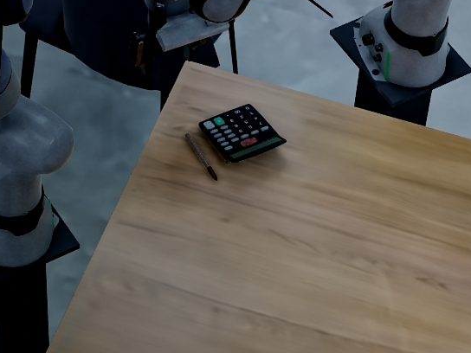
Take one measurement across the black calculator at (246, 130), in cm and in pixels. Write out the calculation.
Physical size ≈ 12.3 cm
Edge pixels: (212, 145), (268, 122)
Size in the image = √((268 − 212)² + (145 − 122)²) = 61 px
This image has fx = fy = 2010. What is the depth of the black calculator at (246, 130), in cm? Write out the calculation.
Distance = focal length × physical size / size in the image = 2010 × 12.3 / 61 = 405.3 cm
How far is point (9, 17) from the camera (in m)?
3.162
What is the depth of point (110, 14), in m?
4.179
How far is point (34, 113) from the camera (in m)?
3.400
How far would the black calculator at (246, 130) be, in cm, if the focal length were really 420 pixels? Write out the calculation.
Distance = focal length × physical size / size in the image = 420 × 12.3 / 61 = 84.7 cm
